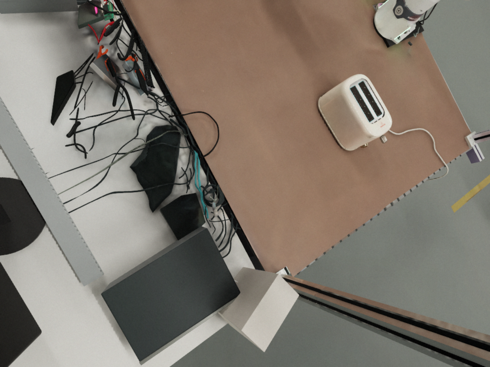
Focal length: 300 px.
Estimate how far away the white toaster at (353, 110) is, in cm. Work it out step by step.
Actual size ≈ 21.9 cm
Edge pixels: (338, 84), (371, 140)
Apparent size = √((371 − 338)² + (140 − 84)²) = 65 px
Depth = focal length × actual size ÷ apparent size = 300 × 21.9 ÷ 65 = 101.1 cm
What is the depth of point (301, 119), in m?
1.082
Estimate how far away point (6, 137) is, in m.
0.760
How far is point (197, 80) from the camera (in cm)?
97.5
